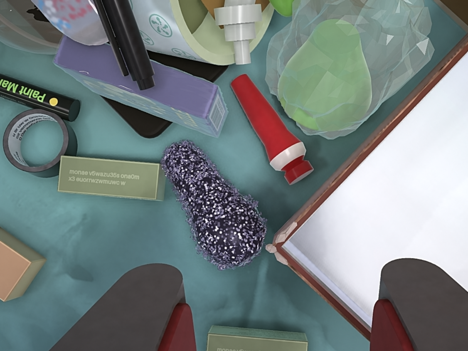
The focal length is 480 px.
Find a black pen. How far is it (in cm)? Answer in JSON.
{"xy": [119, 18], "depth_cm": 20.9}
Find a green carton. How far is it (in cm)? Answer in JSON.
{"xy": [127, 186], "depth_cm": 27.7}
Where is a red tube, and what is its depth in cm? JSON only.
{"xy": [276, 133], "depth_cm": 28.0}
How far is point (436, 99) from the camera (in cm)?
29.6
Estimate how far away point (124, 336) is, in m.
0.12
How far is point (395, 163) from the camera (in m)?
0.29
